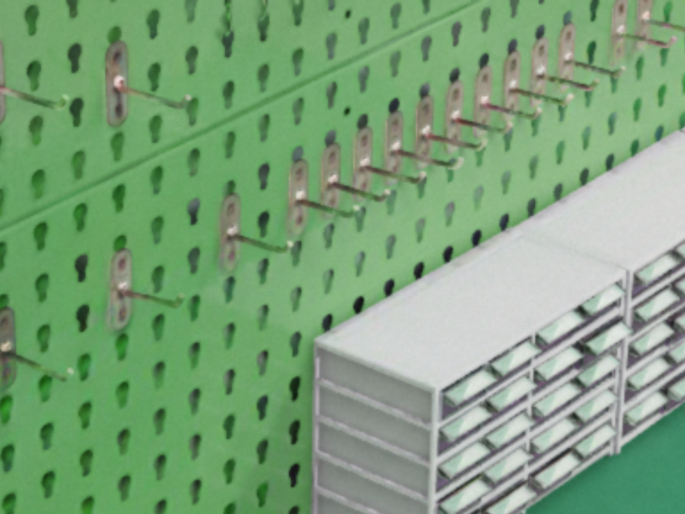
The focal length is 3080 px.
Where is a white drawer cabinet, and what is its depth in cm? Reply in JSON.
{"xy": [405, 439], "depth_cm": 304.0}
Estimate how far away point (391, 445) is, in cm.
305.3
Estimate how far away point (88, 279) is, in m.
2.736
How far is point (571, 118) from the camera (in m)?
3.328
